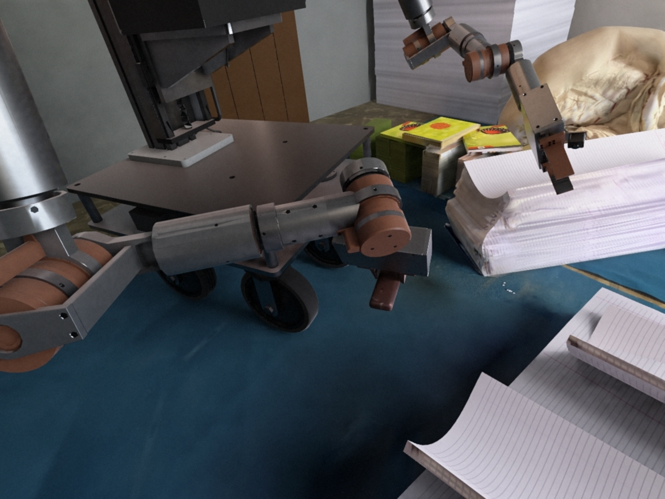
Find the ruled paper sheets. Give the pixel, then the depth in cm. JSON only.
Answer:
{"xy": [619, 337], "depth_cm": 64.1}

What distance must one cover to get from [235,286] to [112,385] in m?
0.370

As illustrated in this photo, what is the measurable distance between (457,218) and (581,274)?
336mm

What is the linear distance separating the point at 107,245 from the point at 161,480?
491 millimetres

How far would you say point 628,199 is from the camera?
2.964ft

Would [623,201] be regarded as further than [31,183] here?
Yes

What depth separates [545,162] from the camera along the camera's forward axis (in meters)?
0.674

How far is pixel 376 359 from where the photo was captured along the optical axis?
0.780 metres

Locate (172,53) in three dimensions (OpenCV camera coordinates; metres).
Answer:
(-0.286, -0.350, 0.640)

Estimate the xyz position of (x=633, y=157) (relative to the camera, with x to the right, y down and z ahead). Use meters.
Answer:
(0.833, -0.254, 0.991)

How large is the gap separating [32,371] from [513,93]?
1226mm

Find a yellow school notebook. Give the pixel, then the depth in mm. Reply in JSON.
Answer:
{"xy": [439, 133], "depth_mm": 1266}

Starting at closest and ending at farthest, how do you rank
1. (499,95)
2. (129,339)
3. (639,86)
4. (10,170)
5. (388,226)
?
(10,170) < (388,226) < (129,339) < (639,86) < (499,95)

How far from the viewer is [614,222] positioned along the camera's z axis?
0.924m

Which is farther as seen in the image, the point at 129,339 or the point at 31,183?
the point at 129,339

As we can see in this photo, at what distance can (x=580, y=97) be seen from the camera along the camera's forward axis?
1305 millimetres

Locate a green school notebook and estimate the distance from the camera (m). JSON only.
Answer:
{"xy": [480, 143], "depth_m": 1.224}

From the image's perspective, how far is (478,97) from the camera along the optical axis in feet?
6.040

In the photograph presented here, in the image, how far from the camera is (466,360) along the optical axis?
75.3cm

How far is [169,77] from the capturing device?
67.5cm
